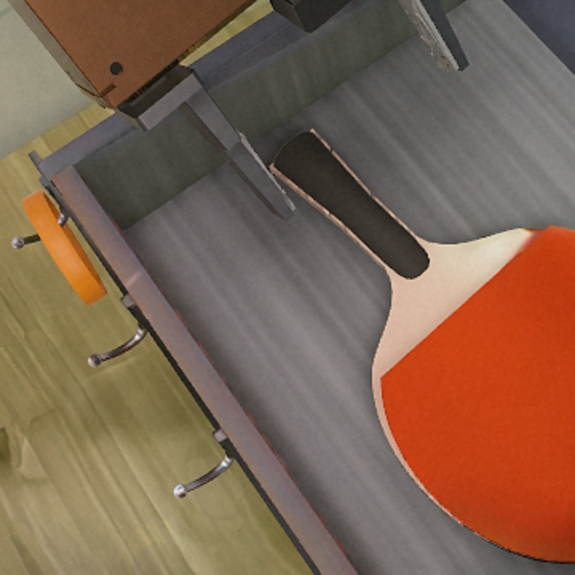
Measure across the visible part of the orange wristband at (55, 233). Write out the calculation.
Real size ≈ 6.5 cm
Endpoints: (31, 195), (97, 300)
Size in pixels = √((97 − 31)² + (300 − 195)²) = 124 px
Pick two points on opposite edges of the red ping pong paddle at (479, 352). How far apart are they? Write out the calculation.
Real size ≈ 14.2 cm
Endpoints: (425, 495), (527, 228)
Size in pixels = √((527 − 425)² + (495 − 228)²) = 286 px
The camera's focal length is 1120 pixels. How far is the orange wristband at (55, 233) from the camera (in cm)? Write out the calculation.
Distance from the camera = focal length × real size ÷ size in pixels = 1120 × 6.5 ÷ 124 = 58.7 cm
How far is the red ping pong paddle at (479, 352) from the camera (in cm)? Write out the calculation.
Distance from the camera = focal length × real size ÷ size in pixels = 1120 × 14.2 ÷ 286 = 55.6 cm
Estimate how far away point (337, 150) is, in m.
0.599
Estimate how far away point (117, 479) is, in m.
0.881
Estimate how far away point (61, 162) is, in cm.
52.4
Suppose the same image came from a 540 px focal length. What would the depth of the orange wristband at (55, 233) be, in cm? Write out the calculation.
Distance from the camera = focal length × real size ÷ size in pixels = 540 × 6.5 ÷ 124 = 28.3 cm
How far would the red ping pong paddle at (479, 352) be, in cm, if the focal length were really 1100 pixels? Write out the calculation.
Distance from the camera = focal length × real size ÷ size in pixels = 1100 × 14.2 ÷ 286 = 54.6 cm
